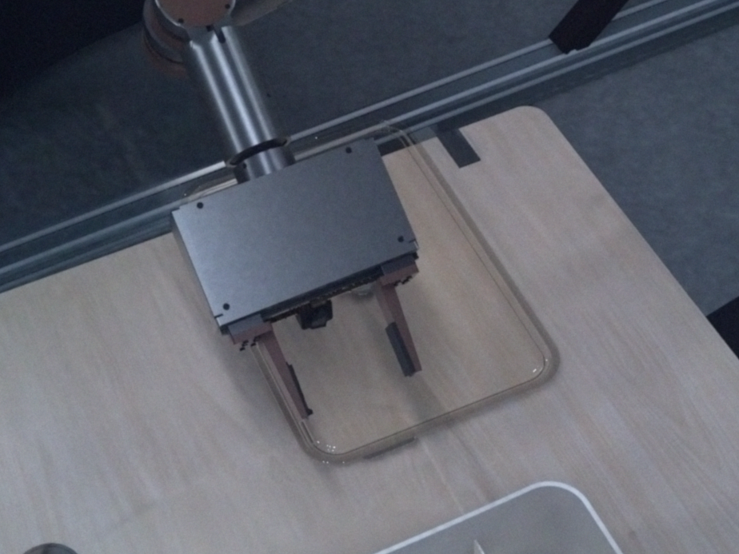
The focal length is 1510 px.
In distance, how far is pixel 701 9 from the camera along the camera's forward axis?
222.0cm

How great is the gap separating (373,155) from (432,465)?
22.4 cm

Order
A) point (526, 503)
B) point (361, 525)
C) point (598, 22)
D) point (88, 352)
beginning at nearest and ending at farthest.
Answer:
point (526, 503) < point (361, 525) < point (88, 352) < point (598, 22)

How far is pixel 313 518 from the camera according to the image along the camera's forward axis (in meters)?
1.034

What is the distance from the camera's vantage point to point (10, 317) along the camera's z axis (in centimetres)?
115.4

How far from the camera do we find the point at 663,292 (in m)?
1.151

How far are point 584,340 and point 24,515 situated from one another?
42.2 cm

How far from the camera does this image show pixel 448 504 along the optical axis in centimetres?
103.8

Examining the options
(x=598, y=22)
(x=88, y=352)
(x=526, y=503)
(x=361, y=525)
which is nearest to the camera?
(x=526, y=503)

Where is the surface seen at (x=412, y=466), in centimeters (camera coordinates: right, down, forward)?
(3.0, 13.3, 105.8)

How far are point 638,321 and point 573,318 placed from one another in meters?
0.049

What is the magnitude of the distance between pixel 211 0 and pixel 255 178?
132 mm

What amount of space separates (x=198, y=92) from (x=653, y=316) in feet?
1.262

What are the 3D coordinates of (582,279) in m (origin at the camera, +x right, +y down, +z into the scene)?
(0.164, 0.002, 1.162)

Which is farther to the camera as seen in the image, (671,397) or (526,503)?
(671,397)

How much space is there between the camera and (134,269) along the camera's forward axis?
1.181 meters

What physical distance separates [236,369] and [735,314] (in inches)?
22.02

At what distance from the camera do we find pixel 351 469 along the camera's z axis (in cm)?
105.8

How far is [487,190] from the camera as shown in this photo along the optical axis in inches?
48.20

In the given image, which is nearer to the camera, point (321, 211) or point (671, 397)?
point (321, 211)

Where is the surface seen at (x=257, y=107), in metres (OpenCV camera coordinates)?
(-0.074, -0.112, 0.997)

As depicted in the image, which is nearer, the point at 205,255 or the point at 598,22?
the point at 205,255

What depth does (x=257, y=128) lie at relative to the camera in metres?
0.993
